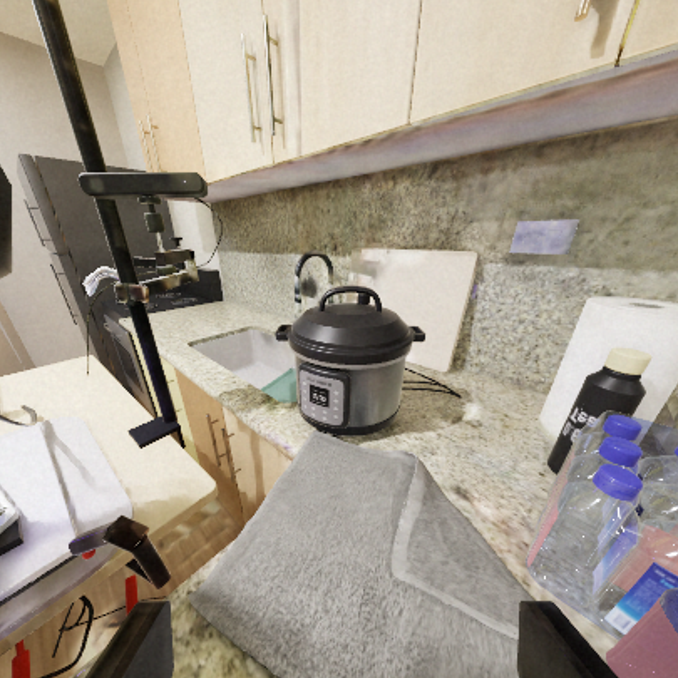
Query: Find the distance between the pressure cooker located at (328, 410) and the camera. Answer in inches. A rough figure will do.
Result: Estimated at 20 inches.
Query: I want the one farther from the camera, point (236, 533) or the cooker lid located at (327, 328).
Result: The farther one is point (236, 533).
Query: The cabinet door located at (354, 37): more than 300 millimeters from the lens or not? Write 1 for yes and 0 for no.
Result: 1
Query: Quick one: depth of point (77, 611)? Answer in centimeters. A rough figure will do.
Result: Roughly 82 centimeters from the viewpoint.
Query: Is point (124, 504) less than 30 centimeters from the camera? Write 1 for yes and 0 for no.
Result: 0
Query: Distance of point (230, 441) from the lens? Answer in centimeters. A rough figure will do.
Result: Depth: 85 centimeters.
